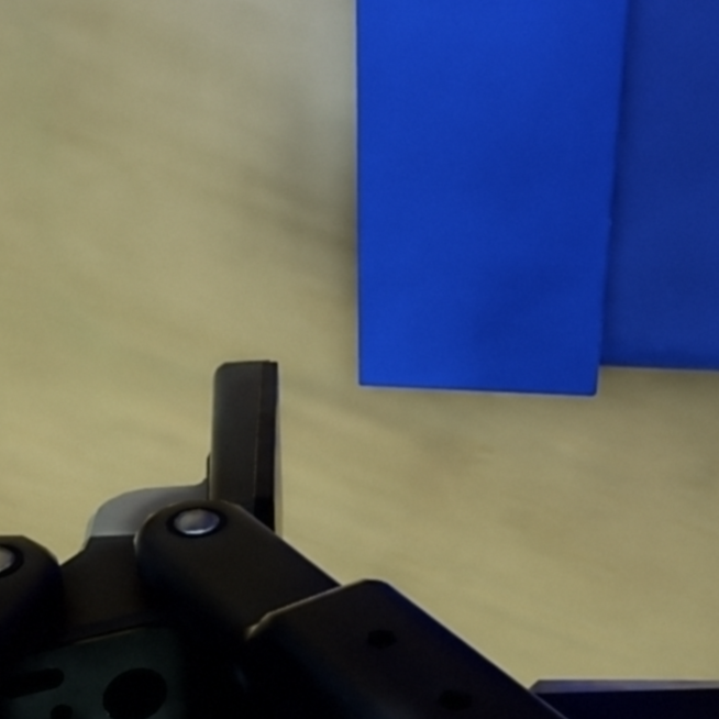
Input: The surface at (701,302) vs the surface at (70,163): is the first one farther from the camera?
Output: No
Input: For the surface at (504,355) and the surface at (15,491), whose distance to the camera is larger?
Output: The surface at (15,491)
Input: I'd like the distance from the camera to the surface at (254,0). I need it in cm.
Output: Roughly 22.7 centimeters
